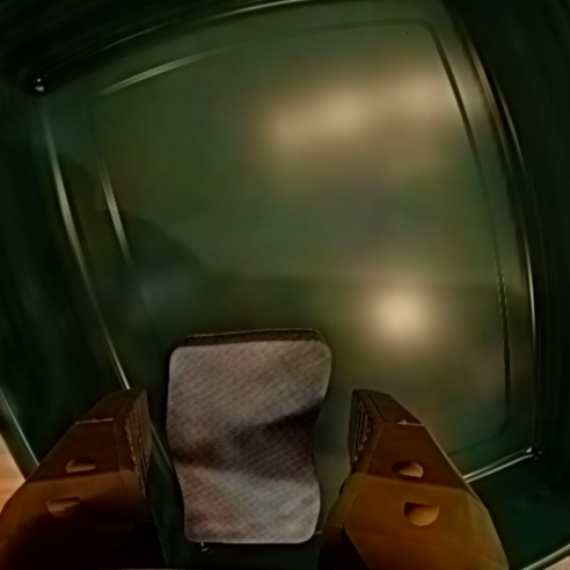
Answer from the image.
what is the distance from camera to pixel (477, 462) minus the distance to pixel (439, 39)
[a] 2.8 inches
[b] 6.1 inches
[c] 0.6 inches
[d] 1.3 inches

[d]

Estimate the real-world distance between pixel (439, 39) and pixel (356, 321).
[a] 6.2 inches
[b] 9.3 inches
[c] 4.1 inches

[a]

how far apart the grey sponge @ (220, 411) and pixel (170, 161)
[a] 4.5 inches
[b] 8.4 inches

[a]

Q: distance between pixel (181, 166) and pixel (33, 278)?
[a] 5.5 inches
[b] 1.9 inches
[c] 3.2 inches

[c]

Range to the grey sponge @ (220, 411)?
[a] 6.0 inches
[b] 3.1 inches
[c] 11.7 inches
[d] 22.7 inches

[a]

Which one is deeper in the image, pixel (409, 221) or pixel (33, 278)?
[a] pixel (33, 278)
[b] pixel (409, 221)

[b]

